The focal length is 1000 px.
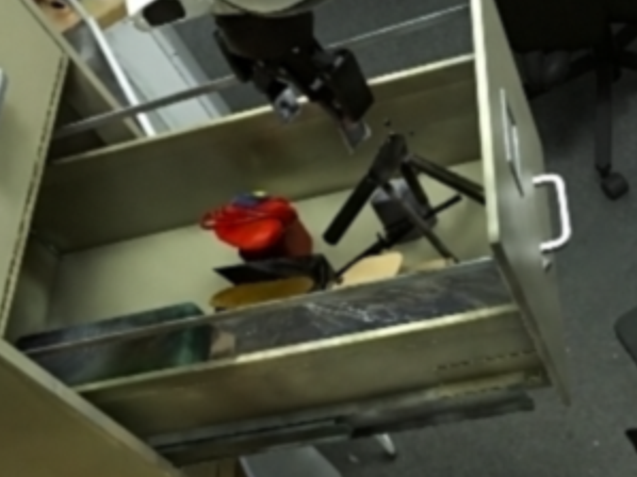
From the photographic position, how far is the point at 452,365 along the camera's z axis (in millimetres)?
950

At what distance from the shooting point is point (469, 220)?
1139 mm

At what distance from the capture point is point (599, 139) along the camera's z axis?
234.8 cm

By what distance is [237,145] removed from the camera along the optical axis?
3.885 ft

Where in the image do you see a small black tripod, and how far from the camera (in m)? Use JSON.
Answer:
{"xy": [388, 160], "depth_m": 0.936}

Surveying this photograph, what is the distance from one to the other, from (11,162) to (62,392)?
8.68 inches

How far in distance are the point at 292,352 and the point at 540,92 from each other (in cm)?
175.6

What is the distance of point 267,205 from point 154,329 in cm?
25.9

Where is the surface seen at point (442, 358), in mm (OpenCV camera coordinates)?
(119, 116, 942)

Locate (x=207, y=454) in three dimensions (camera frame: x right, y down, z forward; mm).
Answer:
(-120, 238, 1095)

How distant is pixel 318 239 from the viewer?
3.980 ft

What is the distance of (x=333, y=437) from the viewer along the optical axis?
1050mm

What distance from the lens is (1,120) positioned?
973mm

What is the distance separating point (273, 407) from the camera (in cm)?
103.5
